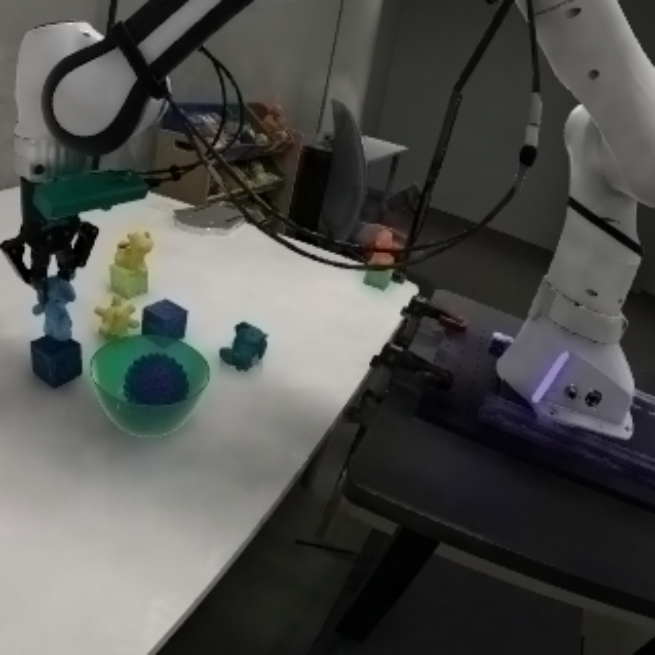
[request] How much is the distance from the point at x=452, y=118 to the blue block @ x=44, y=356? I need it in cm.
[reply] The distance of the point at x=452, y=118 from the blue block @ x=44, y=356 is about 102.6 centimetres.
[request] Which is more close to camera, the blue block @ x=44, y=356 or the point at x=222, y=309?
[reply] Looking at the blue block @ x=44, y=356 and the point at x=222, y=309, what sits nearer the lens is the blue block @ x=44, y=356.
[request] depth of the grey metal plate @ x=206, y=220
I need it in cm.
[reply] The range from the camera to the grey metal plate @ x=206, y=220 is 128.1 centimetres.
